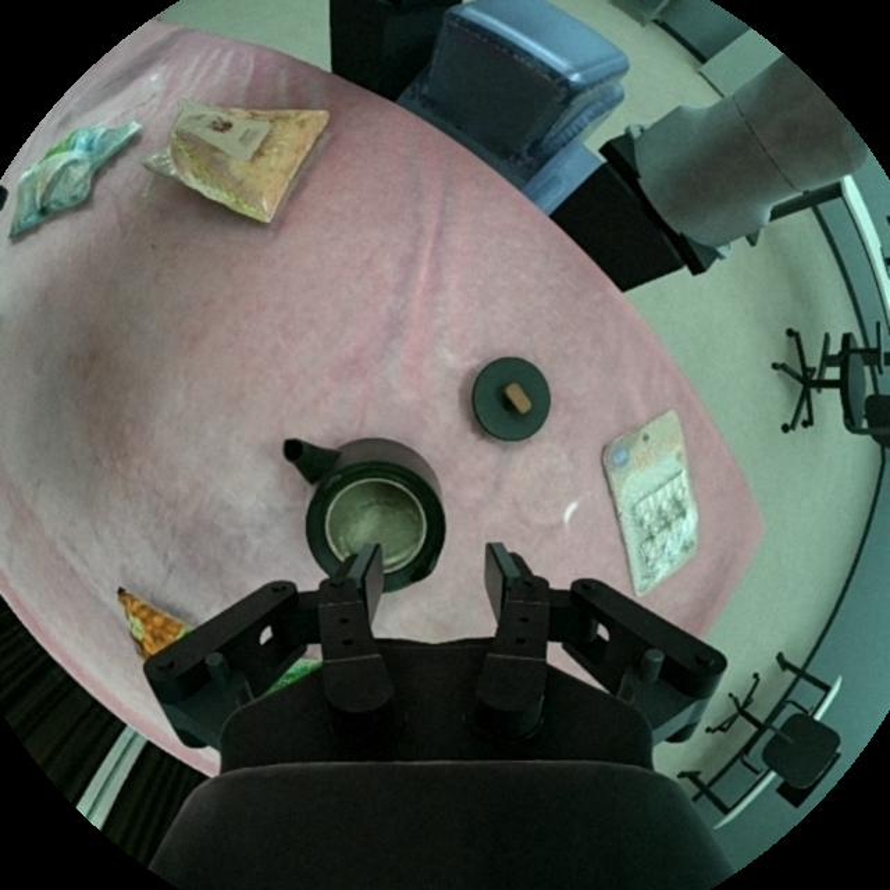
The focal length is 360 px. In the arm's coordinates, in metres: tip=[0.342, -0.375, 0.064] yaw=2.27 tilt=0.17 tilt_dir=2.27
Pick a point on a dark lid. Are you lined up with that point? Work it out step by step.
Dark lid: pixel (511, 402)
Where the gripper would land: (408, 505)
Error right in the image ≈ 0.069 m
Error up in the image ≈ 0.073 m
Image right, in the arm's axes = (cos(yaw), sin(yaw)) = (cos(2.27), sin(2.27)) = (-0.644, 0.765)
Image up, in the arm's axes = (-sin(yaw), cos(yaw)) = (-0.765, -0.644)
Move = error right × image right + error up × image up = 0.069 × (-0.644, 0.765) + 0.073 × (-0.765, -0.644) = (-0.100, 0.006) m
Target = tip + move = (0.342, -0.375) + (-0.100, 0.006) = (0.242, -0.369) m
Distance to move = √((-0.100)² + 0.006²) = 0.100 m
Lined up (within 0.02 m)? 0.100 ≥ 0.02, so no
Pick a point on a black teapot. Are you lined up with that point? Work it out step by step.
Black teapot: pixel (348, 498)
Where the gripper would land: (408, 505)
Error right in the image ≈ -0.042 m
Error up in the image ≈ 0.006 m
Image right, in the arm's axes = (cos(yaw), sin(yaw)) = (cos(2.27), sin(2.27)) = (-0.644, 0.765)
Image up, in the arm's axes = (-sin(yaw), cos(yaw)) = (-0.765, -0.644)
Move = error right × image right + error up × image up = -0.042 × (-0.644, 0.765) + 0.006 × (-0.765, -0.644) = (0.022, -0.036) m
Target = tip + move = (0.342, -0.375) + (0.022, -0.036) = (0.364, -0.411) m
Distance to move = √(0.022² + (-0.036)²) = 0.042 m
Lined up (within 0.02 m)? 0.042 ≥ 0.02, so no
